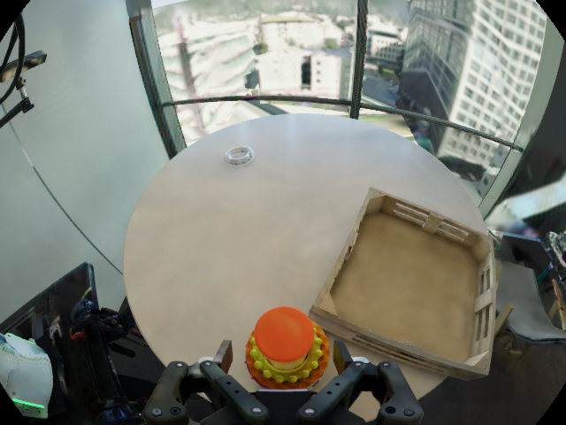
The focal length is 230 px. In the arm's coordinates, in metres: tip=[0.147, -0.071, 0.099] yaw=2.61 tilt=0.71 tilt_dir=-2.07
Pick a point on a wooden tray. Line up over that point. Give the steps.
Wooden tray: at (389, 274)
Where the gripper would land: (285, 357)
Error right in the image ≈ 0.181 m
Error up in the image ≈ 0.126 m
Image right, in the arm's axes = (cos(yaw), sin(yaw)) = (cos(2.61), sin(2.61)) = (-0.862, 0.507)
Image up, in the arm's axes = (-sin(yaw), cos(yaw)) = (-0.507, -0.862)
Move = error right · image right + error up · image up = 0.181 · (-0.862, 0.507) + 0.126 · (-0.507, -0.862) = (-0.220, -0.017) m
New position = tip + move = (0.147, -0.071) + (-0.220, -0.017) = (-0.073, -0.088) m
Distance to move = √((-0.220)² + (-0.017)²) = 0.221 m
Lined up before the move (within 0.02 m)? 0.221 ≥ 0.02, so no
